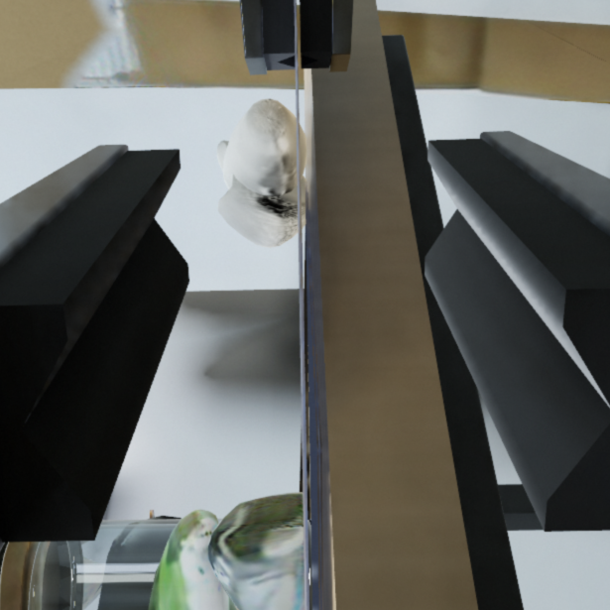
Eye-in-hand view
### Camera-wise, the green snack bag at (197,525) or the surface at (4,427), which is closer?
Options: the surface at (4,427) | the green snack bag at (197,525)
the surface at (4,427)

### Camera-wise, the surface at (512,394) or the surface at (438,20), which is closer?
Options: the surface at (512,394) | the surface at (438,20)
the surface at (512,394)

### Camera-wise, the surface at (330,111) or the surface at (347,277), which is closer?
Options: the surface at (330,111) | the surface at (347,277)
the surface at (347,277)

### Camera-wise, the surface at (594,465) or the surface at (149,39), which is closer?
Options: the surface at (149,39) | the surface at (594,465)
the surface at (594,465)

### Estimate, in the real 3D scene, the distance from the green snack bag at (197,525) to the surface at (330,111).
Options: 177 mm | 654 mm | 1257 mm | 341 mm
341 mm

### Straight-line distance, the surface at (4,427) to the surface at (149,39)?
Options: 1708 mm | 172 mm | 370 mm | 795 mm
1708 mm

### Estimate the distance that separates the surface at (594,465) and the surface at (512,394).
16 mm

